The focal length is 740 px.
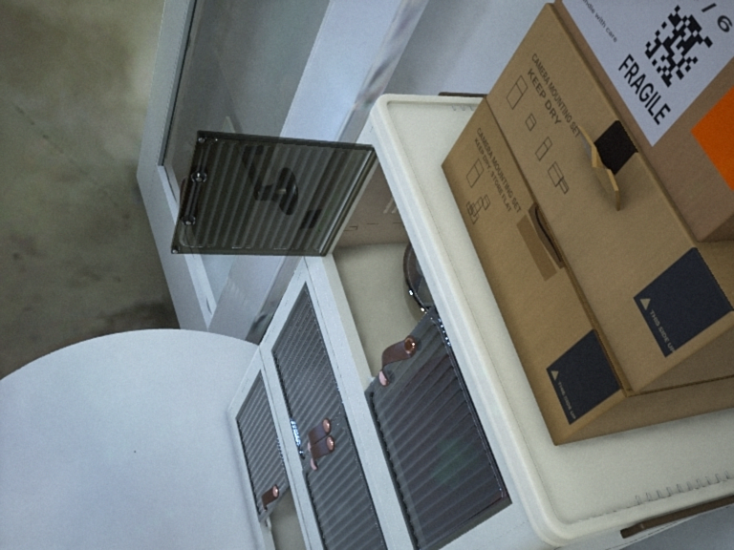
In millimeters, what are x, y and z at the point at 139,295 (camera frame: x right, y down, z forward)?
(-707, 64, 2297)

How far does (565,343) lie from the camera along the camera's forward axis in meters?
0.60

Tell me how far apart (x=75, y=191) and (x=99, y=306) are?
0.44 metres

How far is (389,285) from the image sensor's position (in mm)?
1011

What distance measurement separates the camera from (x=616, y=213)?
545 millimetres

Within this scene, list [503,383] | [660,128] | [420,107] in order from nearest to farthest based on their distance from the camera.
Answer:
[660,128], [503,383], [420,107]

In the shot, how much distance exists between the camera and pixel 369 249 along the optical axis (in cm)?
103.4

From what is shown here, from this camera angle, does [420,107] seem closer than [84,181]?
Yes

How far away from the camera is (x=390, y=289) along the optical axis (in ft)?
3.30

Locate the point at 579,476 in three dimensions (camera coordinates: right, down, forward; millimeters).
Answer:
(175, 166, 609)

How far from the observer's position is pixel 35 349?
2.09 m

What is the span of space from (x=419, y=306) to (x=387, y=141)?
238 millimetres

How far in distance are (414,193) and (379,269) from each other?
1.011ft

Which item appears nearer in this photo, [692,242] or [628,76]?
[692,242]

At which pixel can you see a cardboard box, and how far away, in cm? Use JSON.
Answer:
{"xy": [681, 294], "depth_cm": 49.7}

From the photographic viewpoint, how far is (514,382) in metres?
0.64

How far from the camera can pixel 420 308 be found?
927 mm

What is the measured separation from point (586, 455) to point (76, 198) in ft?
7.06
